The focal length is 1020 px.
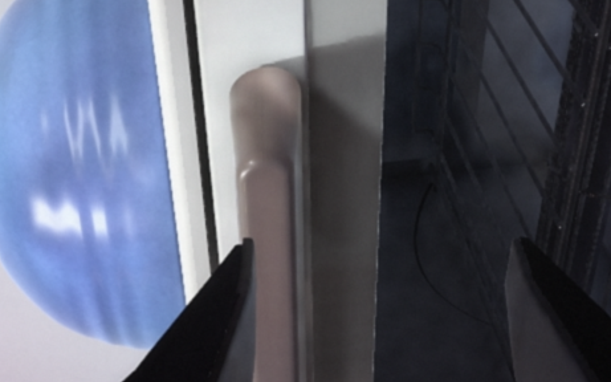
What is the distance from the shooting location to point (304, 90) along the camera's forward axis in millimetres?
213

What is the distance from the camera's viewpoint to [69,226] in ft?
0.90

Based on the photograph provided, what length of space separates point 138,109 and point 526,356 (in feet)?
0.48

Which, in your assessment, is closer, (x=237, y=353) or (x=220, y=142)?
(x=237, y=353)

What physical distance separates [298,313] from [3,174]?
10.6 centimetres

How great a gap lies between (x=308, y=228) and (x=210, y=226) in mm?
26

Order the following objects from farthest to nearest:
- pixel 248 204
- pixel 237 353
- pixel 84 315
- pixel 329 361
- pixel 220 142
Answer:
1. pixel 84 315
2. pixel 329 361
3. pixel 220 142
4. pixel 248 204
5. pixel 237 353

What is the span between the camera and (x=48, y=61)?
0.904ft

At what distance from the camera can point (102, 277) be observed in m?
0.28

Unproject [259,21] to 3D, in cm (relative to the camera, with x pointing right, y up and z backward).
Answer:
(-0.9, 3.4, -20.1)

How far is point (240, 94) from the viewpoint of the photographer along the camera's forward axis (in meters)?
0.20

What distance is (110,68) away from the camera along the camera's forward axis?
269mm

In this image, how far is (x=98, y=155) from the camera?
0.878 ft

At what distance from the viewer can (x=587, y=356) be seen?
0.13 m

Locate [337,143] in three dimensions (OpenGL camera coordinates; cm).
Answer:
(0.7, 1.0, -22.5)

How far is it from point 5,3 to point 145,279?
453 millimetres

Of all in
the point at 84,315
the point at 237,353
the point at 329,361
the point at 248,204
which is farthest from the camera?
the point at 84,315

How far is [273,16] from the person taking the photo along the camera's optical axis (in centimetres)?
20.1

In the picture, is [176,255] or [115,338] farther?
[115,338]

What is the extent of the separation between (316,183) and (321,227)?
0.01 meters

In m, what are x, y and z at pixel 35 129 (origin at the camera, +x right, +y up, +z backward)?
(-0.072, 0.017, -0.273)
